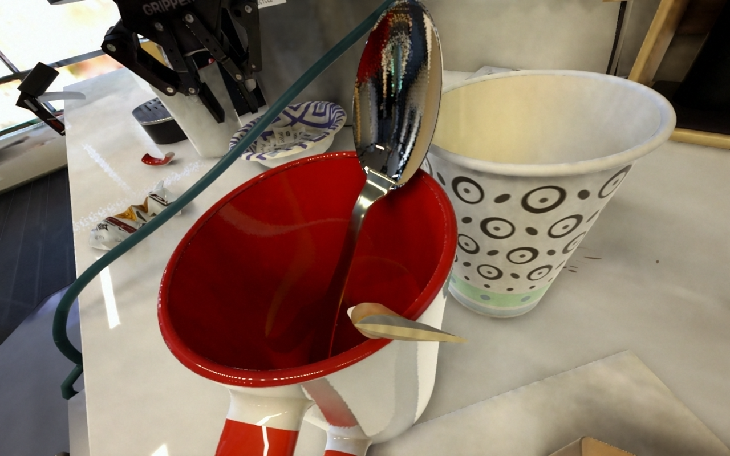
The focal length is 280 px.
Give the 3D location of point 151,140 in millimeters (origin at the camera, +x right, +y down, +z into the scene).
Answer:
(-399, -164, 521)

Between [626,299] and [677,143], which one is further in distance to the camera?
[677,143]

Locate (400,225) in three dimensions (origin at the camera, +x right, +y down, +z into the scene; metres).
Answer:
(0.015, -0.001, 0.120)

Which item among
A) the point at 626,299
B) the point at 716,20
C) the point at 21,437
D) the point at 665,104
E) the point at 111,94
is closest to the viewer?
the point at 665,104

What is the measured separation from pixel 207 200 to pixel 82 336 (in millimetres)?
165

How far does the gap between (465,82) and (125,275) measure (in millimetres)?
319

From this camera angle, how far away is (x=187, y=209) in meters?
0.32

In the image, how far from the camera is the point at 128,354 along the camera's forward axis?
0.644ft

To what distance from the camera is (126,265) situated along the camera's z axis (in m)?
0.27

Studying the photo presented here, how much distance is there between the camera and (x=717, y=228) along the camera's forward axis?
0.601 ft

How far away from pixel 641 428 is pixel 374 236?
0.14 m

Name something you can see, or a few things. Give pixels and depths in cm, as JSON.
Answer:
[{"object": "stir stick", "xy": [368, 322], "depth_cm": 2.1}, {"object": "metal spoon", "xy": [387, 62], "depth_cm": 8.8}]

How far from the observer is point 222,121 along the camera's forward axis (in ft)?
1.03

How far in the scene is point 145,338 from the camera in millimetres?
204

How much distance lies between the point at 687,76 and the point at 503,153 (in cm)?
26.3

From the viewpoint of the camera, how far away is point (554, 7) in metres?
0.35

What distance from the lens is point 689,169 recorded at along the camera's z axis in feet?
0.74

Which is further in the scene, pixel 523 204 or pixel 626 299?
pixel 626 299
